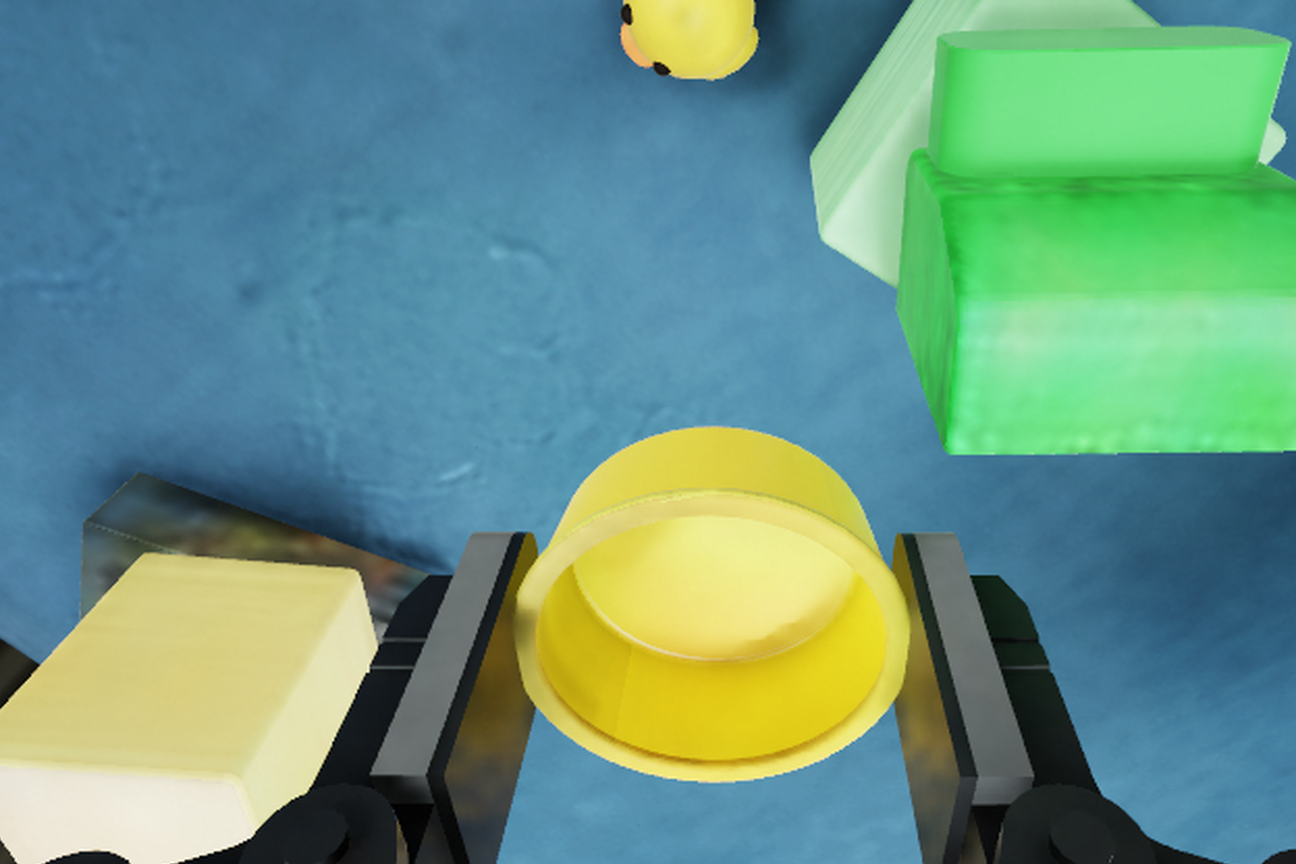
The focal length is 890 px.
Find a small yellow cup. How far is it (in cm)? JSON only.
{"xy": [744, 588], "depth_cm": 12.1}
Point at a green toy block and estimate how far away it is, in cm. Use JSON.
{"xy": [1018, 295], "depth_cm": 13.7}
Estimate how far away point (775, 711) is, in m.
0.121
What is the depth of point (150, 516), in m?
0.298
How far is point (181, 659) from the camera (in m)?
0.254
